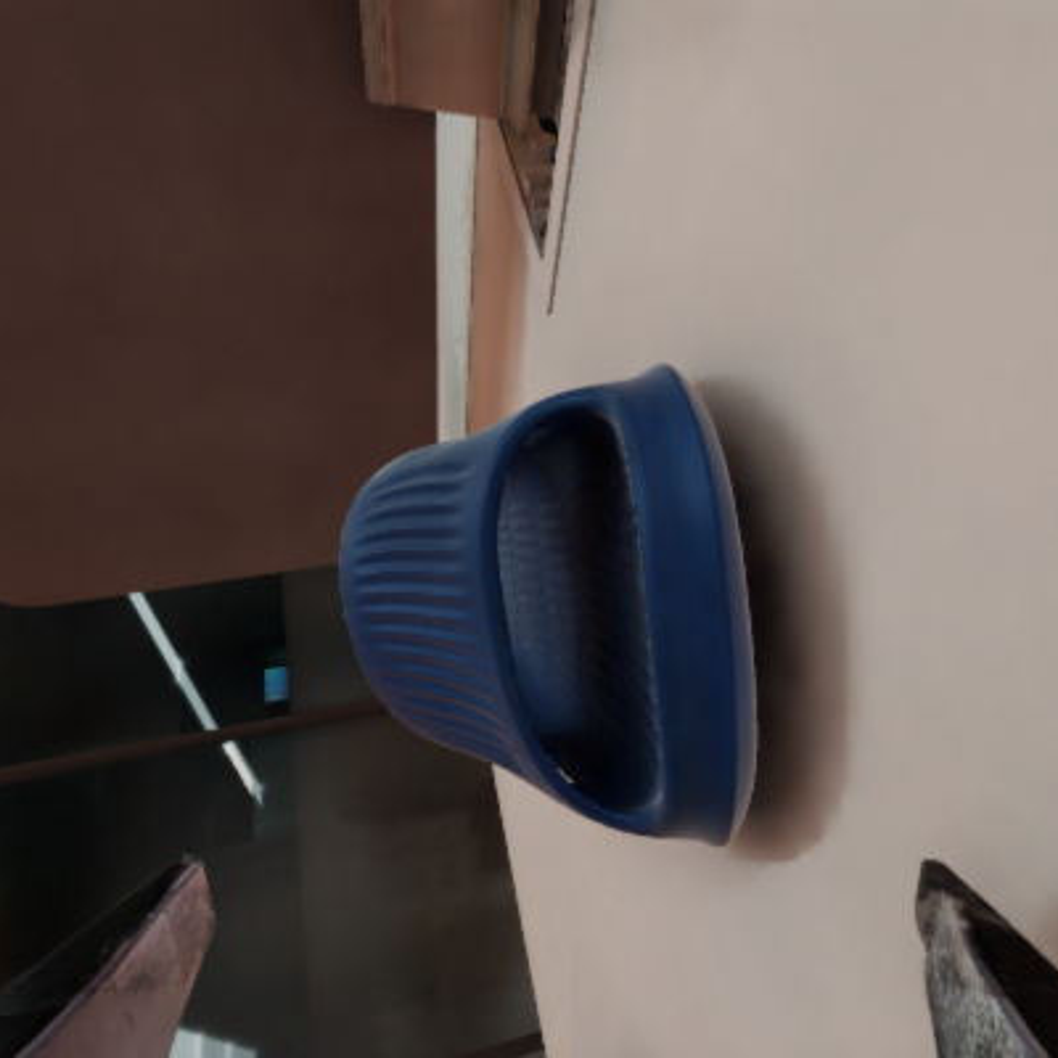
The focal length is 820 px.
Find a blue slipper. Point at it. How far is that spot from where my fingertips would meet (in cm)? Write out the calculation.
Where the fingertips would meet: at (554, 905), depth: about 10.1 cm
Blue slipper: at (585, 667), depth: about 25.6 cm
Forward = object depth - fingertip depth = 25.6 - 10.1 = 15.5 cm
Right of the fingertips: about -0.3 cm
Down from the fingertips: about -0.3 cm
Total distance = sqrt(forward^2 + right^2 + down^2) = sqrt(15.5^2 + (-0.3)^2 + (-0.3)^2) = 15.5 cm
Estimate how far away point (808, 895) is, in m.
0.168
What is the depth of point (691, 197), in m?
0.179
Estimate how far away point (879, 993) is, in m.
0.146
